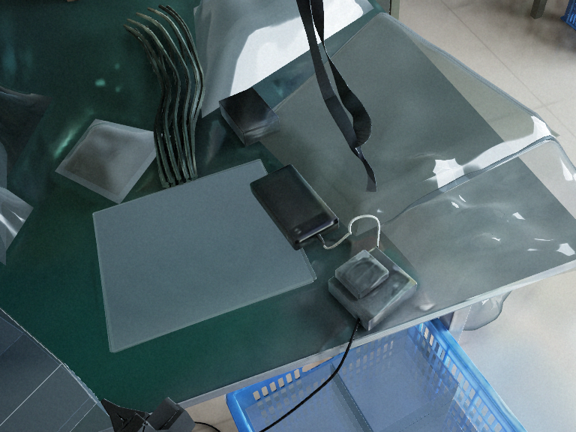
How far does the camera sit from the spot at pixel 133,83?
45 inches
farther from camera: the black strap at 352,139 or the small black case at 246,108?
the small black case
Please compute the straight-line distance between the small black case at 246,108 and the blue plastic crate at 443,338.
24 inches
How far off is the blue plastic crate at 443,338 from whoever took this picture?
42 inches
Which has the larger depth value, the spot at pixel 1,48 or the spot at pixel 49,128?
the spot at pixel 1,48
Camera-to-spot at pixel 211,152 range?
38 inches
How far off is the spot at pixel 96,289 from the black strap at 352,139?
18 inches
